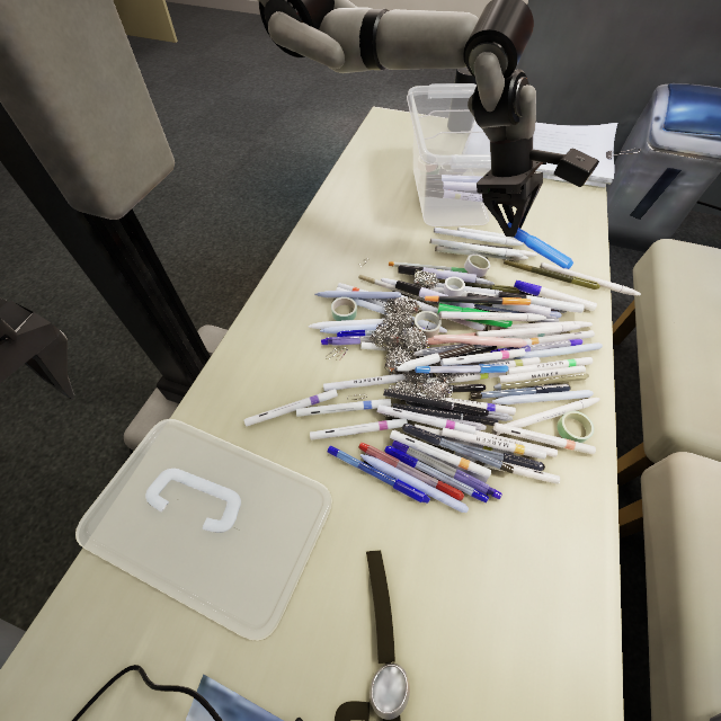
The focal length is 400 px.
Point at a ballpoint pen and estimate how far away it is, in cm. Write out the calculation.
Position in the image: (472, 491)
Edge pixels: (385, 448), (487, 499)
Size in pixels = sqrt((487 - 385)**2 + (499 - 448)**2) = 114 px
Actual size ~ 14.3 cm
Distance from the camera = focal length * actual size / size in pixels = 400 * 14.3 / 114 = 50.2 cm
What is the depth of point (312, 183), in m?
2.203
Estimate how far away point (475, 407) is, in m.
0.564
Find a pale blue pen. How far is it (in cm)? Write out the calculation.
Position in the image: (390, 295)
Edge pixels: (314, 294), (400, 294)
Size in pixels = 400 - 314 = 86 px
Actual size ~ 15.0 cm
Distance from the camera = focal length * actual size / size in pixels = 400 * 15.0 / 86 = 69.8 cm
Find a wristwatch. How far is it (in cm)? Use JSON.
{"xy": [382, 690], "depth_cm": 40.1}
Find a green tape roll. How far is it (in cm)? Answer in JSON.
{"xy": [577, 416], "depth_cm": 57.3}
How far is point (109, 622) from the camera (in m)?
0.442
